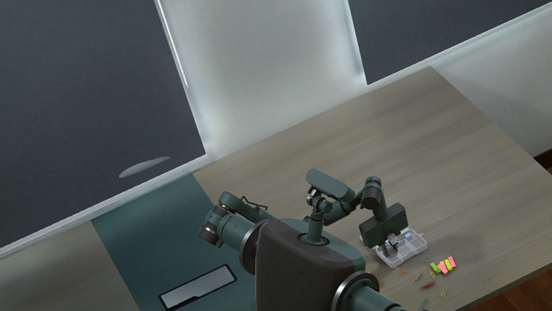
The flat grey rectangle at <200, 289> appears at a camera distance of 4.44 m.
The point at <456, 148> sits 4.72 m from the camera.
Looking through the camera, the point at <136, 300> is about 4.47 m away.
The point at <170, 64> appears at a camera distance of 4.67 m.
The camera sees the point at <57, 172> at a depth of 4.70 m.
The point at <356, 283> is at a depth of 3.58 m.
